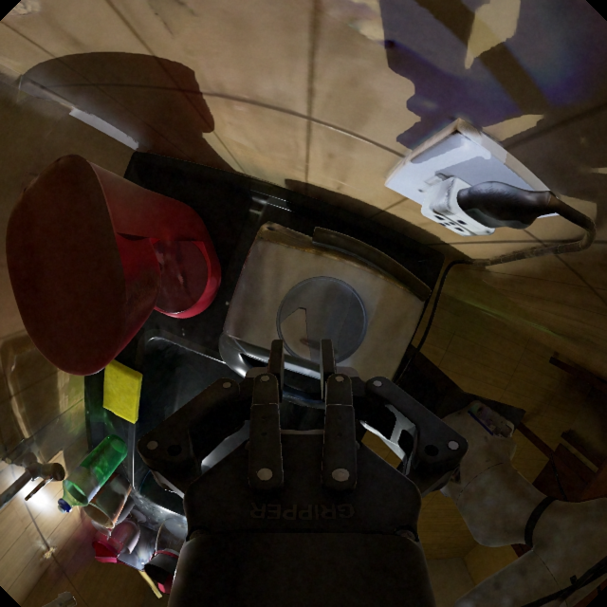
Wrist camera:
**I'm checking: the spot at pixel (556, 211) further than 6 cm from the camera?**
yes

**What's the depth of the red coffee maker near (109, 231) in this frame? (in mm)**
157 mm

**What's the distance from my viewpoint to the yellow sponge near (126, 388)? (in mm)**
426 mm

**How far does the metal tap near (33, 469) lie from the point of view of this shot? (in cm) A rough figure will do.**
23 cm

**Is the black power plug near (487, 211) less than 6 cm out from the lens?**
no

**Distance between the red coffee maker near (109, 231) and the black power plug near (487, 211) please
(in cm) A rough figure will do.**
22 cm

